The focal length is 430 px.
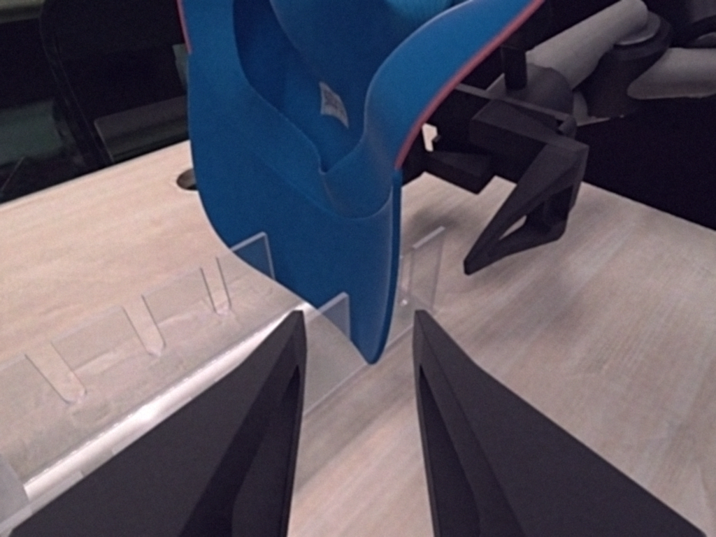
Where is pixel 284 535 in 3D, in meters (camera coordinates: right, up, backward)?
(-0.016, -0.059, -0.094)

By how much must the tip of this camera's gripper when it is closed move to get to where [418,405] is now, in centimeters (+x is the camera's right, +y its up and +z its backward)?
(1.5, -1.9, 1.0)

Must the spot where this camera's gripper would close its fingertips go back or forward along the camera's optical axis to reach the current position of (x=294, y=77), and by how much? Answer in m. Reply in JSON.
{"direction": "forward", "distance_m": 0.094}

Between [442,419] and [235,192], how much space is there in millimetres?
177

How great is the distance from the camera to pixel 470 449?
6.3 centimetres

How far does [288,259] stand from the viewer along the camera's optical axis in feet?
0.790

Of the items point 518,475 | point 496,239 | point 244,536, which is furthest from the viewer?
point 496,239

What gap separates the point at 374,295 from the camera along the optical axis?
174mm

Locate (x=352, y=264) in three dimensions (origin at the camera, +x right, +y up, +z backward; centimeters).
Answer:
(-0.2, 0.2, -19.3)

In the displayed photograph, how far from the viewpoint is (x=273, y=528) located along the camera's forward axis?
8.9cm

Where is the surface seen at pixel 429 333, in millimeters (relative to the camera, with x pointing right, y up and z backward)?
(16, -15, -96)

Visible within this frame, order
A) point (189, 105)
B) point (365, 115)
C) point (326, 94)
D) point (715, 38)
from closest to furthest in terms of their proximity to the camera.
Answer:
1. point (365, 115)
2. point (326, 94)
3. point (189, 105)
4. point (715, 38)

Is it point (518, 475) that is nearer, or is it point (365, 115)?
point (518, 475)

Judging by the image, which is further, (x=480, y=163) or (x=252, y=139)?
(x=480, y=163)

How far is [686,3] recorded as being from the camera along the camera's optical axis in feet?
0.930

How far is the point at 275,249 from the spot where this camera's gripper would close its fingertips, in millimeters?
136

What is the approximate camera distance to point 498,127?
0.252 metres

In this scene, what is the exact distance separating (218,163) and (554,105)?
0.213 meters

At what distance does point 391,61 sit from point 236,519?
116 mm

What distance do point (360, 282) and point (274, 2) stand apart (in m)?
0.113

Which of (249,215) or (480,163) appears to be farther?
(480,163)

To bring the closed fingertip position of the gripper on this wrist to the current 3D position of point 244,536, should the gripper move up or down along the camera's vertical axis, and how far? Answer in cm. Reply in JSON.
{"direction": "down", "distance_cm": 3.9}

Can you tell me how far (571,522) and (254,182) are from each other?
8.23 inches

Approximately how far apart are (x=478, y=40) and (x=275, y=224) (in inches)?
6.27

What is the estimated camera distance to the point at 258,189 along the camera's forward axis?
22.7 cm

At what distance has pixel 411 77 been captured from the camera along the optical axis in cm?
10.6

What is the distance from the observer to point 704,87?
0.275 metres
